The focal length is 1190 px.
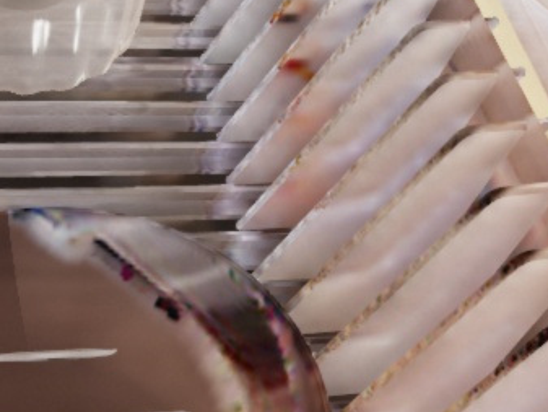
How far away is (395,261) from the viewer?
29.4 cm

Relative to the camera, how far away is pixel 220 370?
0.292 meters

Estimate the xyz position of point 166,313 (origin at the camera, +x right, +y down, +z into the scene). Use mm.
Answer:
(-27, 27, 300)

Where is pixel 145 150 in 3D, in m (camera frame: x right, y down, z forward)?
(-0.037, -0.016, 0.345)

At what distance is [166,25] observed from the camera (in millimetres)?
382

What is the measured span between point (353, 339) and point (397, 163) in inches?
1.77

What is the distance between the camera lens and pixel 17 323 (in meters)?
0.295

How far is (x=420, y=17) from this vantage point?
0.307 m

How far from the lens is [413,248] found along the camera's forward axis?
29.2 centimetres

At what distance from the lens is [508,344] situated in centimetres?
26.3

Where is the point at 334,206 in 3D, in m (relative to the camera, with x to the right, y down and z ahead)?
(0.015, 0.000, 0.301)

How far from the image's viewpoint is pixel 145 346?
297mm

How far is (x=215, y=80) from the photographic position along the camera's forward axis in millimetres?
373
